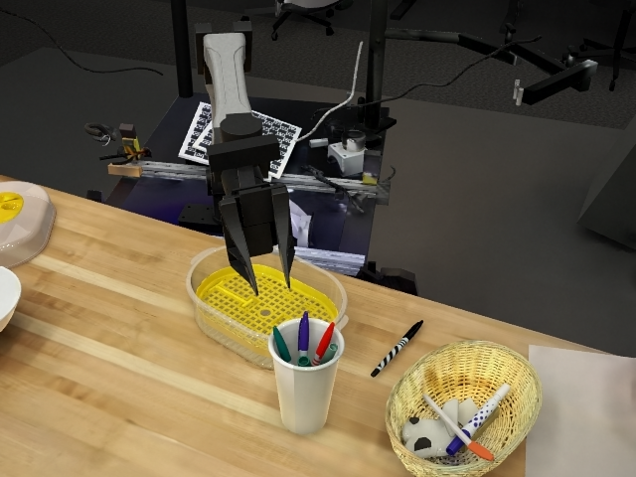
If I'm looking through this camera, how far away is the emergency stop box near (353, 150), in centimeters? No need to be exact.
172 cm
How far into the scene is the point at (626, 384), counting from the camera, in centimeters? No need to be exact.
104 cm
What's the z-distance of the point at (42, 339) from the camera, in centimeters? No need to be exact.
110 cm
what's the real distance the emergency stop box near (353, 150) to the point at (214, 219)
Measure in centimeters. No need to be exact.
39 cm
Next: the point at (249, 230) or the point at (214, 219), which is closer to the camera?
the point at (249, 230)
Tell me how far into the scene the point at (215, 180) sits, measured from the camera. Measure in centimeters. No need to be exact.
108 cm
